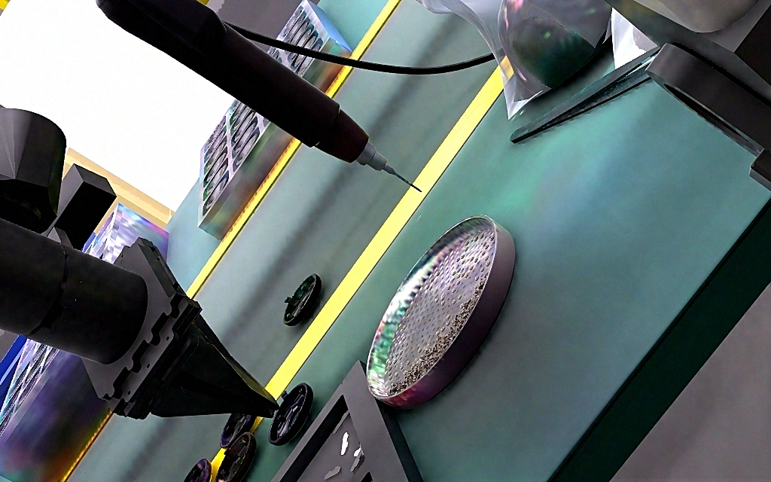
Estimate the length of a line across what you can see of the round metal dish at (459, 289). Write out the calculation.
Actual size: about 10.9 cm
Edges: (383, 402), (500, 225)
Apparent size = sqrt((500 - 383)^2 + (402 - 225)^2) = 212 px
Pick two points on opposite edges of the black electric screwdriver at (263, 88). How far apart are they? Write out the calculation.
Actual size: about 3.0 cm
Edges: (251, 108), (280, 62)
Apparent size = sqrt((280 - 251)^2 + (108 - 62)^2) = 54 px
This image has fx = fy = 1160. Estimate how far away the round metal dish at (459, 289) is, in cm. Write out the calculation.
Depth = focal length * actual size / apparent size = 1160 * 10.9 / 212 = 59.6 cm
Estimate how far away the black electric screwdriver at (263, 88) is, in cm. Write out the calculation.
Depth = focal length * actual size / apparent size = 1160 * 3.0 / 54 = 64.4 cm
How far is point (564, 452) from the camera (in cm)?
45.3
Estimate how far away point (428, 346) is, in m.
0.613
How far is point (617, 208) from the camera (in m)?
0.527
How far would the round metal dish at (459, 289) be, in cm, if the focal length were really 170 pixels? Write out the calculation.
Depth = focal length * actual size / apparent size = 170 * 10.9 / 212 = 8.7 cm
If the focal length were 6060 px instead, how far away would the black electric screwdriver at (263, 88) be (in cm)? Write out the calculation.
Depth = focal length * actual size / apparent size = 6060 * 3.0 / 54 = 336.7 cm
